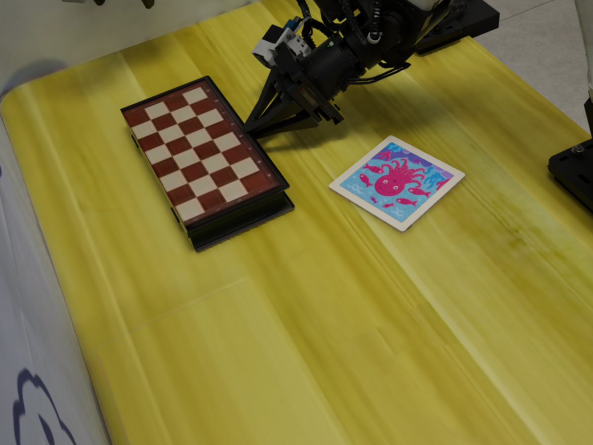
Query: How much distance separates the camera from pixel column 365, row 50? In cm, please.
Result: About 81.0 cm
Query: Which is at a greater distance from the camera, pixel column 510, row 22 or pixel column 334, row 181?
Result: Pixel column 510, row 22
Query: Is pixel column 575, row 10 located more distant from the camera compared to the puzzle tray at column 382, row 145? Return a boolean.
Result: True
